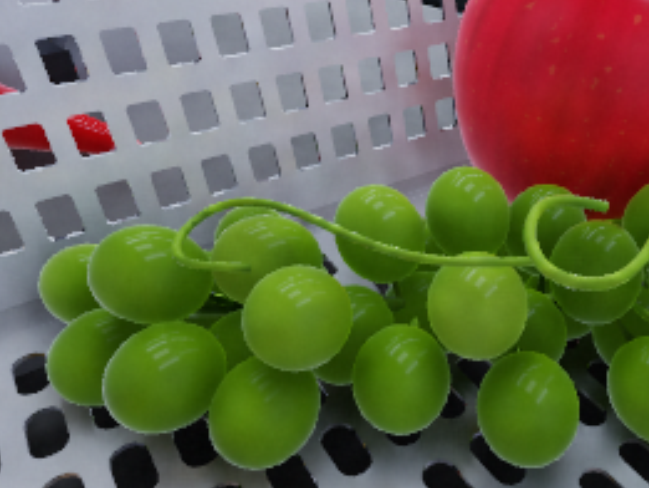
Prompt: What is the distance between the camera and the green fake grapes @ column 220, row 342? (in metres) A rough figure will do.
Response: 0.10

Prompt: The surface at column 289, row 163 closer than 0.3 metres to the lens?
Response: Yes

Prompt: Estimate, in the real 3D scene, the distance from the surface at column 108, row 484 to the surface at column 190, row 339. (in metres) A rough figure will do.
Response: 0.03

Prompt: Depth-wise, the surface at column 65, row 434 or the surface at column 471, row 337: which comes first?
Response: surface at column 471, row 337

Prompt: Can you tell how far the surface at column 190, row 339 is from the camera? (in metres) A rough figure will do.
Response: 0.09

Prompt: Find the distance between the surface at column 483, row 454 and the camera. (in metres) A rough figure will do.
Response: 0.10

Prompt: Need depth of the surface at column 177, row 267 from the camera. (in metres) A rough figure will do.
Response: 0.10

